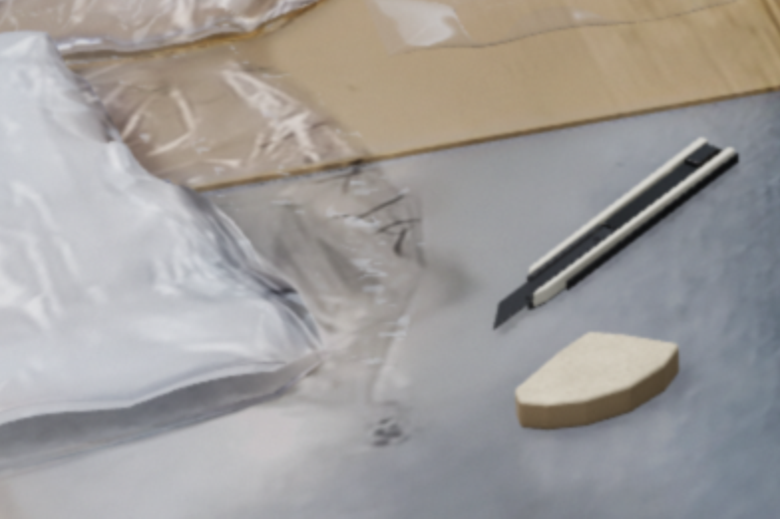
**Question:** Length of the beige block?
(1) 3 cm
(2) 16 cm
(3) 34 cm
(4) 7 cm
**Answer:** 4

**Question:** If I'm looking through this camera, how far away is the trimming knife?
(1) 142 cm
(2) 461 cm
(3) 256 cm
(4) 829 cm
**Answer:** 3

